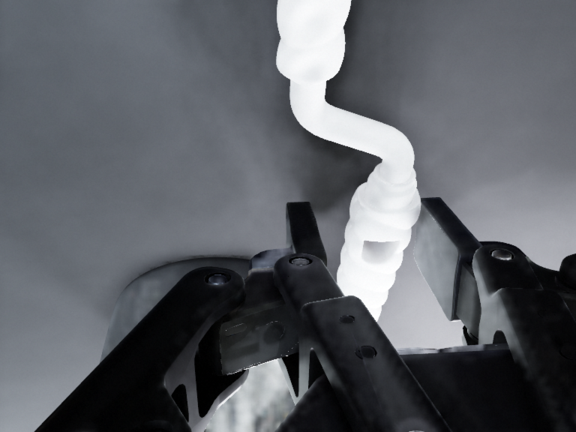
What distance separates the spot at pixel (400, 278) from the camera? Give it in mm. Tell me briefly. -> From the viewpoint of this photo, the spot at pixel (400, 278) is 222mm away.
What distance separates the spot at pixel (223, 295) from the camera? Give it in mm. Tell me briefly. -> From the viewpoint of this photo, the spot at pixel (223, 295) is 113mm away.
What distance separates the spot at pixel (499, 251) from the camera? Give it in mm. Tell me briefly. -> From the viewpoint of this photo, the spot at pixel (499, 251) is 129mm away.
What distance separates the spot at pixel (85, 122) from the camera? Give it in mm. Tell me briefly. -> From the viewpoint of this photo, the spot at pixel (85, 122) is 156mm away.
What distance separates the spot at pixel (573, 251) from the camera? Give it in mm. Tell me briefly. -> From the viewpoint of this photo, the spot at pixel (573, 251) is 212mm away.
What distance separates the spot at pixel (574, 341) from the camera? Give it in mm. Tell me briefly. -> From the viewpoint of this photo, the spot at pixel (574, 341) is 92mm away.
